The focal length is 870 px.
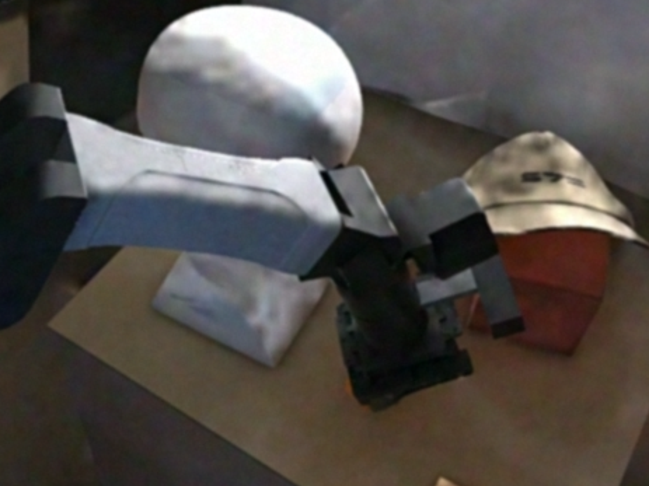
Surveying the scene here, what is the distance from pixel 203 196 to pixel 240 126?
16.4 centimetres

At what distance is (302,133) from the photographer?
0.662 metres

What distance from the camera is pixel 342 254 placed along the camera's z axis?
584 mm

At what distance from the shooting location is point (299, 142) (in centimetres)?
66.5

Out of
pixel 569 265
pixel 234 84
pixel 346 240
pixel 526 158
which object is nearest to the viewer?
pixel 346 240

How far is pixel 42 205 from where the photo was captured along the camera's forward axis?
42.9 cm

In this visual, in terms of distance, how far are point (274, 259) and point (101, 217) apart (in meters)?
0.132

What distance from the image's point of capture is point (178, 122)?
682 millimetres

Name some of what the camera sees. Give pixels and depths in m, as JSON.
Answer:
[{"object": "beige baseball cap", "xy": [564, 195], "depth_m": 0.866}]

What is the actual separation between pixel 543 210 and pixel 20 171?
51.7 cm

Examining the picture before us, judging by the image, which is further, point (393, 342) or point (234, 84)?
point (393, 342)

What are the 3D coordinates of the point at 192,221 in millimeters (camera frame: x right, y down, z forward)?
(-79, -13, 514)

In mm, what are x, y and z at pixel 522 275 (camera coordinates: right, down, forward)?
(183, 30, 827)

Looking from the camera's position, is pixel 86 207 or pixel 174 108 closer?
pixel 86 207

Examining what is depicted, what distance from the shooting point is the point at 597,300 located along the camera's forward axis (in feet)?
2.682

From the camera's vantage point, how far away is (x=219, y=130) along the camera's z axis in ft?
2.180

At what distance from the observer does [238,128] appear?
65.8 centimetres

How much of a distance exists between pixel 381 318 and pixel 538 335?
0.266 meters
